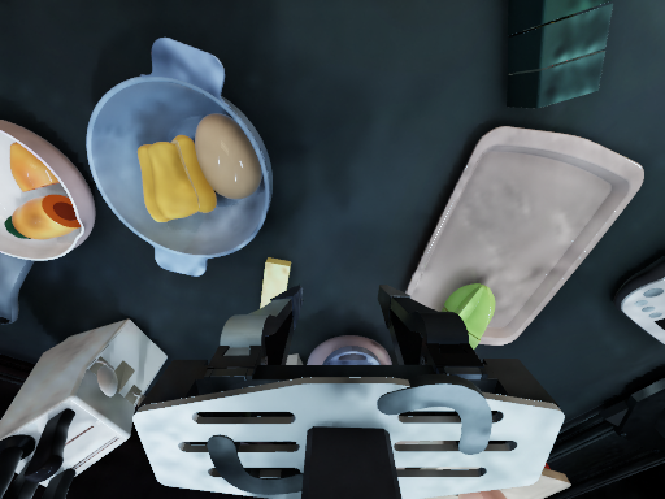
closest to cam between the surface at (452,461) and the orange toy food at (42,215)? The surface at (452,461)
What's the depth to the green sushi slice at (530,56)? 0.166 metres
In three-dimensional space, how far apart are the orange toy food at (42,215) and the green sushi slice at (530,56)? 0.367 metres
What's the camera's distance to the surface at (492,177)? 0.227 metres
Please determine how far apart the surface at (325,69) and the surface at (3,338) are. 0.490 metres
